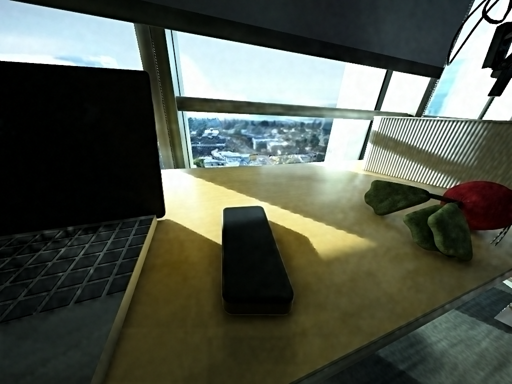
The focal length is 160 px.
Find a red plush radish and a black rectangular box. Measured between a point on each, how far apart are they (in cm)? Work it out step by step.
Red plush radish: pixel (431, 234), depth ≈ 20.4 cm
Black rectangular box: pixel (245, 241), depth ≈ 17.7 cm
Offset across the image ≈ 23.4 cm
Depth offset = 20.4 - 17.7 = 2.7 cm
Straight-line distance = √(offset across the image² + depth offset²) = √(23.4² + 2.7²) = 23.6 cm
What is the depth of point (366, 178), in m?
0.455
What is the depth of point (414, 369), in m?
0.650
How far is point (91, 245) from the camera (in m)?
0.170
